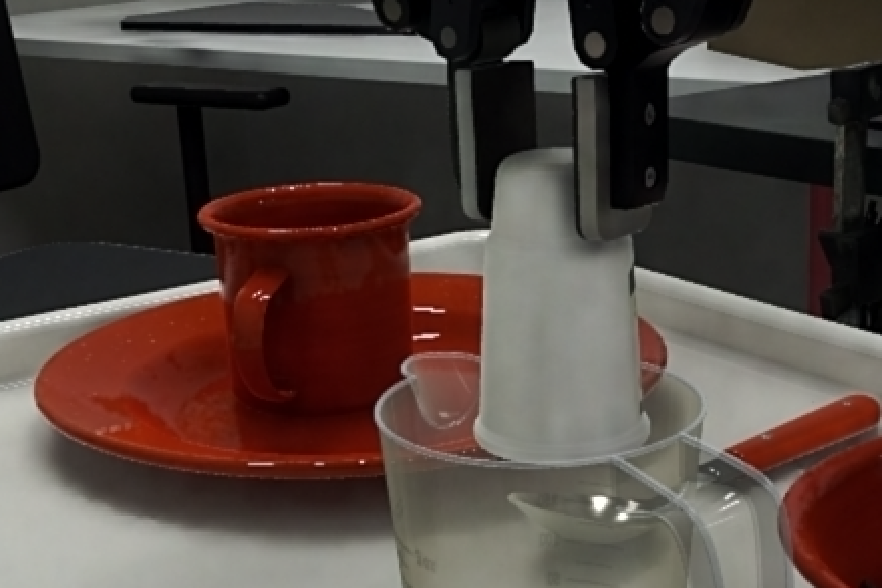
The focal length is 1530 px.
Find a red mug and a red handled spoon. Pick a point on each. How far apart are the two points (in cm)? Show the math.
Red mug: pixel (335, 335), depth: about 61.0 cm
Red handled spoon: pixel (790, 444), depth: about 56.0 cm
Difference in the image plane: about 17.7 cm
Depth difference = 61.0 - 56.0 = 5.0 cm
Distance = sqrt(difference in the image plane^2 + depth difference^2) = sqrt(17.7^2 + 5.0^2) = 18.4 cm
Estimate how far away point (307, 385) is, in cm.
61.6
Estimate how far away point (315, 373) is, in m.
0.61
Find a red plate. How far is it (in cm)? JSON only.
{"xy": [176, 379], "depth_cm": 66.8}
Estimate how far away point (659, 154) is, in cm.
34.8
